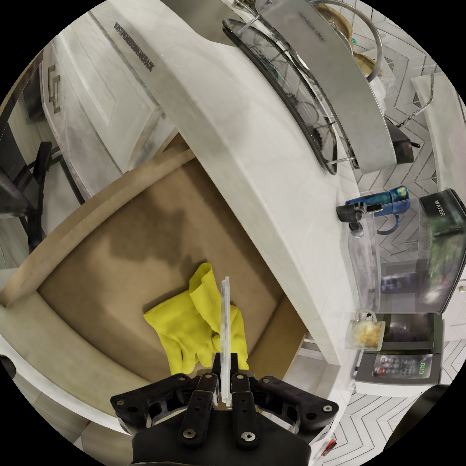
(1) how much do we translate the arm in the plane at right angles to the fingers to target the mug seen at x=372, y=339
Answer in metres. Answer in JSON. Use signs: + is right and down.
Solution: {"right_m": 0.296, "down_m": 0.085}
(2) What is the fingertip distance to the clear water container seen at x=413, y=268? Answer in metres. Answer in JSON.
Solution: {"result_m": 0.335}
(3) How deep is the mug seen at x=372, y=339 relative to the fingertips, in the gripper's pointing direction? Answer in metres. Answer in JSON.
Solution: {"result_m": 0.127}
